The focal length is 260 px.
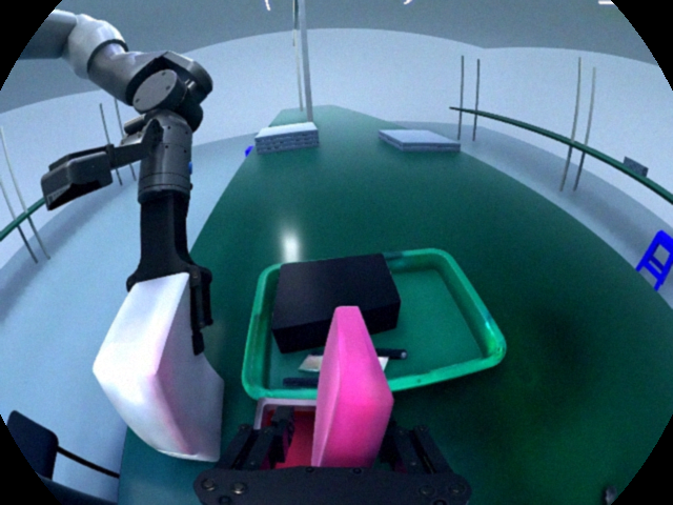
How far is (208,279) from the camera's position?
214mm

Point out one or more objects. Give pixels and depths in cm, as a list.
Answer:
- green tray [448, 305]: 31.2 cm

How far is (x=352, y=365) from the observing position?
0.110 metres

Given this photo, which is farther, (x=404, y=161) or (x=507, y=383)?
(x=404, y=161)

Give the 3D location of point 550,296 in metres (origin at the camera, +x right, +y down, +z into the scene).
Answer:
(0.336, 0.068, 0.301)

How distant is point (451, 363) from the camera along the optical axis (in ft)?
0.797

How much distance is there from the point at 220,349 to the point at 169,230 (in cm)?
15.8

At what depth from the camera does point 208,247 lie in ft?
1.519

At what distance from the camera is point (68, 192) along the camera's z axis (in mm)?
107

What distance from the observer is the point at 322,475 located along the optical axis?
0.211ft

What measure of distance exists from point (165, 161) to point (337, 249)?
300mm

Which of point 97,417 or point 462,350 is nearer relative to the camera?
point 462,350

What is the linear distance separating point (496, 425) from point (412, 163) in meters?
0.821

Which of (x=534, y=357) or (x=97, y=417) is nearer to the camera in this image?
(x=534, y=357)

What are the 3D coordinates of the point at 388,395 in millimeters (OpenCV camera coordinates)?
(21, 56, 89)

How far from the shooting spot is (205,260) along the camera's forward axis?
1.407 ft

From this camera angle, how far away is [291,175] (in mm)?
780

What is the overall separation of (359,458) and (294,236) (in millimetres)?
418
